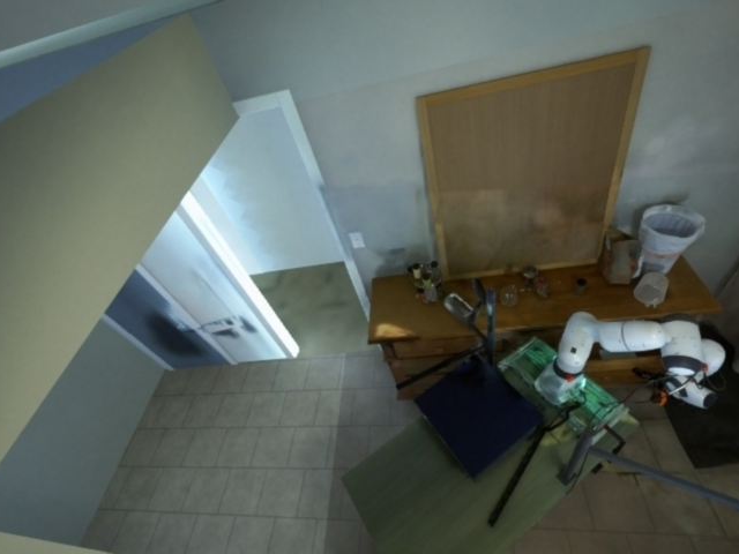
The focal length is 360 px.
closer: the dark blue box at (486, 434) or the framed rectangular panel at (545, 203): The dark blue box
lens-to-pixel (633, 289) distance: 1.89 metres
pixel (627, 289) camera depth: 1.90 metres
